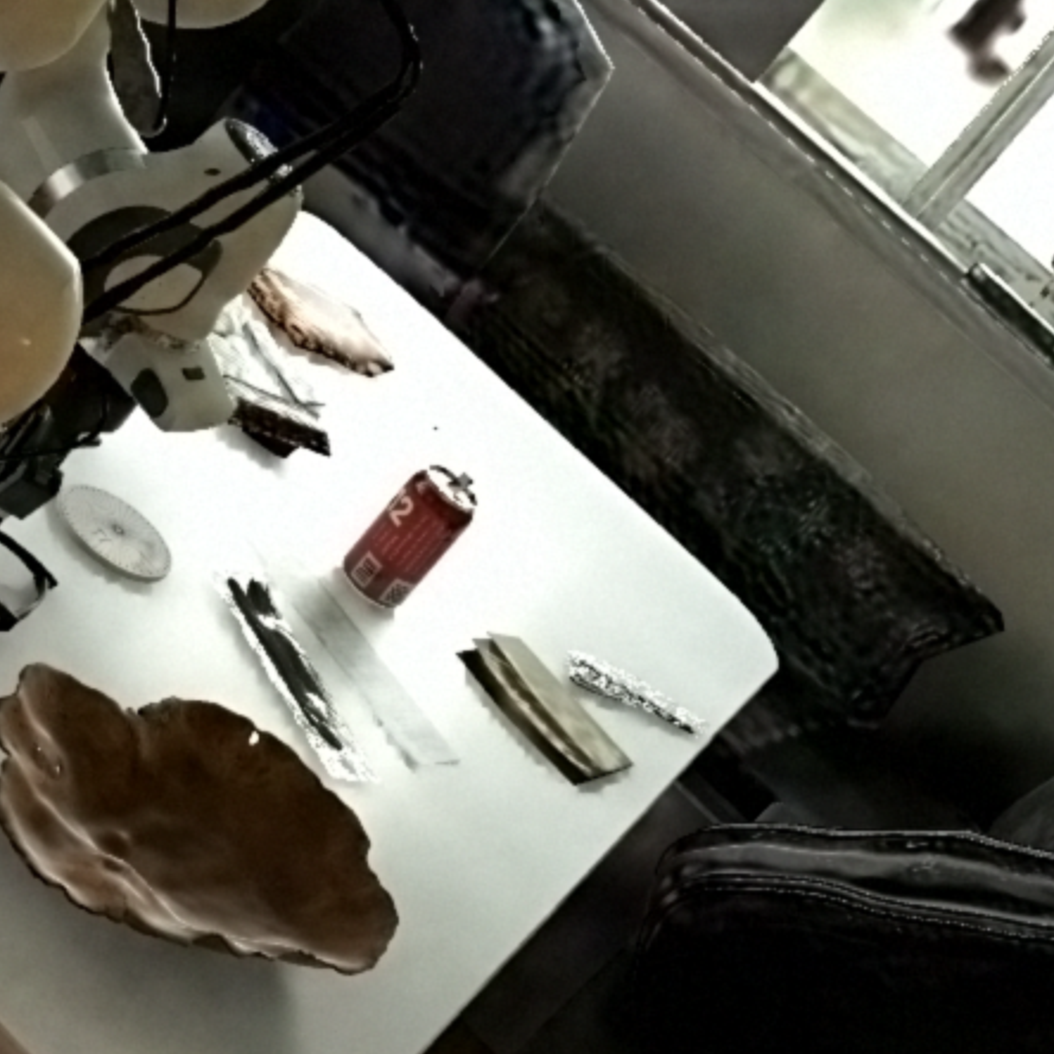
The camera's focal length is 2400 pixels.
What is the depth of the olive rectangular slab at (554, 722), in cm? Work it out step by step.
Actual size ≈ 16.5 cm
Edges: (478, 638), (603, 776)
Size in the image = √((603 - 478)² + (776 - 638)²) = 186 px
Depth = focal length · actual size / size in the image = 2400 · 16.5 / 186 = 212.9 cm
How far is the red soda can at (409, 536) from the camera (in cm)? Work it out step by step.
Actual size ≈ 13.8 cm
Edges: (361, 594), (464, 472)
Size in the image = √((464 - 361)² + (594 - 472)²) = 160 px
Depth = focal length · actual size / size in the image = 2400 · 13.8 / 160 = 207.0 cm
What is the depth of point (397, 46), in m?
3.189
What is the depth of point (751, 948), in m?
2.143
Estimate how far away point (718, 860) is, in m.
2.272
